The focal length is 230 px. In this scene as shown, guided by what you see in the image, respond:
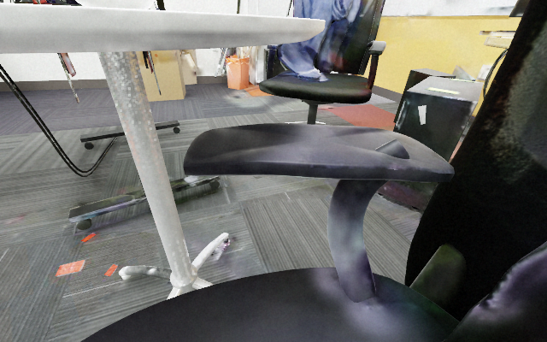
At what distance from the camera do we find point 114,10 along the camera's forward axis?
0.111 meters

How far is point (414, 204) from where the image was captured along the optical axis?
3.592 feet

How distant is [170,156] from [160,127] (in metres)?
0.328

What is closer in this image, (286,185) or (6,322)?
(6,322)

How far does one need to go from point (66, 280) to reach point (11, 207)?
0.595 meters

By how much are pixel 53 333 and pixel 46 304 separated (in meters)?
0.107

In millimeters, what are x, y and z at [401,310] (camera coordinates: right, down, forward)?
(130, 142, 236)

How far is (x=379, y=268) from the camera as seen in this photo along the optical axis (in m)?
0.837

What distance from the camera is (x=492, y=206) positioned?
231mm

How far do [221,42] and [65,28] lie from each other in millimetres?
81

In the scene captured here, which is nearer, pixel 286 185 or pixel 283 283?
pixel 283 283

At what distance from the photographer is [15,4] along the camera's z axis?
0.096m

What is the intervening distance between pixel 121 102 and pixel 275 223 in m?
0.763

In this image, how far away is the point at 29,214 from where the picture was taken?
3.276 feet

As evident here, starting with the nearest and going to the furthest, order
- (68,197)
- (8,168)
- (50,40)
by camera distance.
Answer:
(50,40) < (68,197) < (8,168)

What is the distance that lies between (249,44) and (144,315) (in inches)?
10.39

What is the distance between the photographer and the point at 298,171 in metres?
0.174

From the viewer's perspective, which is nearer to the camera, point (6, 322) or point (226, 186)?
point (6, 322)

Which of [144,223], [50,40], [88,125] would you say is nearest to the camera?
[50,40]

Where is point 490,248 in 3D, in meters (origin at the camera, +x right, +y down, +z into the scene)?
(0.217, 0.077, 0.232)

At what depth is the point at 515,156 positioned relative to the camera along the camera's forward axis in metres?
0.218

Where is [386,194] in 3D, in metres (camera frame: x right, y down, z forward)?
(0.565, 0.117, 1.158)

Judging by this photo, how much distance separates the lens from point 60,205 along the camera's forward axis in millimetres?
1050
